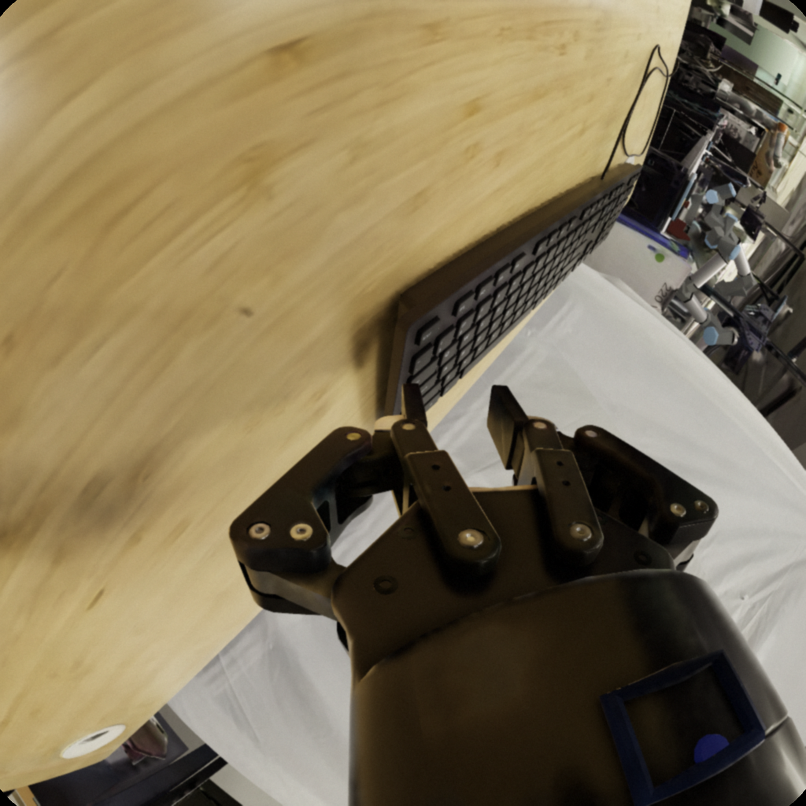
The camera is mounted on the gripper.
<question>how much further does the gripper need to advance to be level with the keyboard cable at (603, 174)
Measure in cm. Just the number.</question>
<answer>19.0</answer>
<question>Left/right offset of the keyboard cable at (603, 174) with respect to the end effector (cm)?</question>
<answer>17.3 to the right</answer>
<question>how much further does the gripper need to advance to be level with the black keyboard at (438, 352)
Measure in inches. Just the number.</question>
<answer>1.7</answer>
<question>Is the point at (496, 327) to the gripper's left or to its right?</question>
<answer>right</answer>
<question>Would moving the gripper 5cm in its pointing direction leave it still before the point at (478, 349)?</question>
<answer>Yes.</answer>
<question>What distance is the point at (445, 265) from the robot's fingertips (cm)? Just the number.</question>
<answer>7.5</answer>
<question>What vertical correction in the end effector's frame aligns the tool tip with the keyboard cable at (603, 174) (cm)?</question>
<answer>14.8 up</answer>
